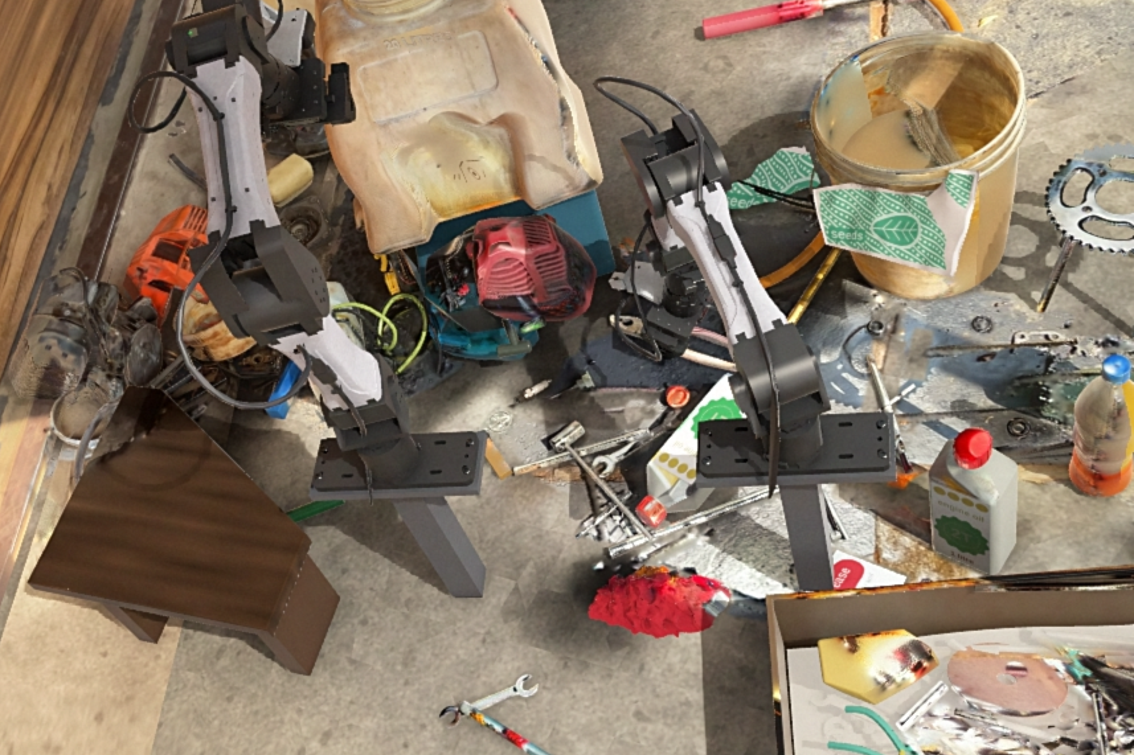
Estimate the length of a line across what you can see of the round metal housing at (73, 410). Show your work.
Actual size ≈ 9.1 cm
Edges: (58, 437), (88, 387)
Apparent size = √((88 − 58)² + (437 − 387)²) = 58 px
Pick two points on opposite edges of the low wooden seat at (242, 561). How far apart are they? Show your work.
Actual size ≈ 40.8 cm
Edges: (79, 480), (336, 608)
Apparent size = √((336 − 79)² + (608 − 480)²) = 287 px
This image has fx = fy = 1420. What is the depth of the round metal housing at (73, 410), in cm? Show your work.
Distance = focal length × actual size / apparent size = 1420 × 9.1 / 58 = 222.8 cm
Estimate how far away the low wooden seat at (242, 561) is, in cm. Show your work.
Distance = focal length × actual size / apparent size = 1420 × 40.8 / 287 = 201.9 cm
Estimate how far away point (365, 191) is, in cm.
187.9
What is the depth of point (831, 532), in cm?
181.4
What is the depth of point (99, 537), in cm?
194.2
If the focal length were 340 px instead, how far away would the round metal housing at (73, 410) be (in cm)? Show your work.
Distance = focal length × actual size / apparent size = 340 × 9.1 / 58 = 53.3 cm
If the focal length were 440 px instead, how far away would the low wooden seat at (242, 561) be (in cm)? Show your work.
Distance = focal length × actual size / apparent size = 440 × 40.8 / 287 = 62.6 cm
